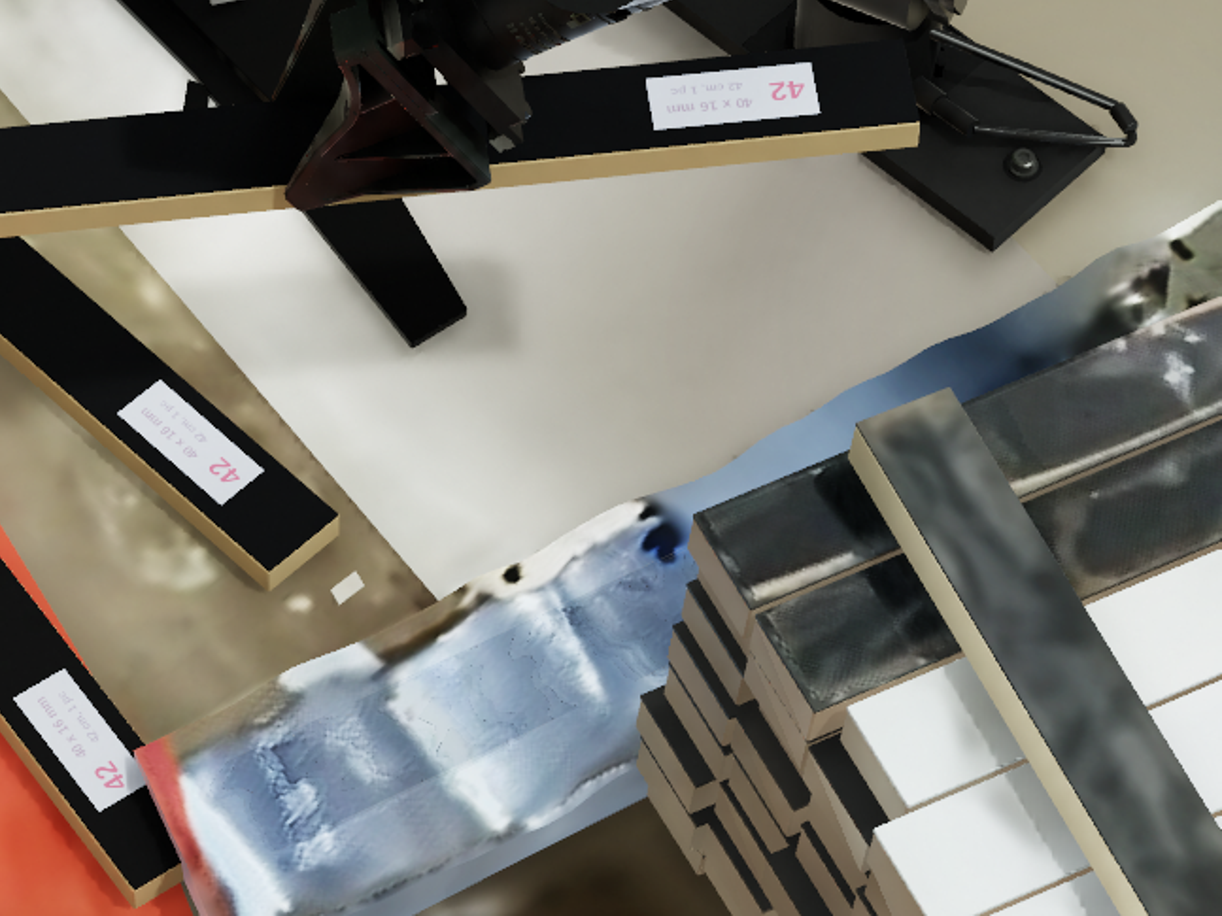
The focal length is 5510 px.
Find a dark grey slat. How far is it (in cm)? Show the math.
Location: (996, 569)
Edges: (991, 697), (1099, 632)
Size in pixels = √((1099 − 991)² + (697 − 632)²) = 126 px
Physical size ≈ 4.4 cm
Distance = focal length × physical size / size in pixels = 5510 × 4.4 / 126 = 192.4 cm
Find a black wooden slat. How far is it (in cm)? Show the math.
Location: (235, 146)
Edges: (57, 123), (68, 230)
Size in pixels = √((68 − 57)² + (230 − 123)²) = 108 px
Physical size ≈ 4.2 cm
Distance = focal length × physical size / size in pixels = 5510 × 4.2 / 108 = 214.3 cm
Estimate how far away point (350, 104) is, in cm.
196.7
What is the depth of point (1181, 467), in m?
1.997
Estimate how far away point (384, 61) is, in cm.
193.8
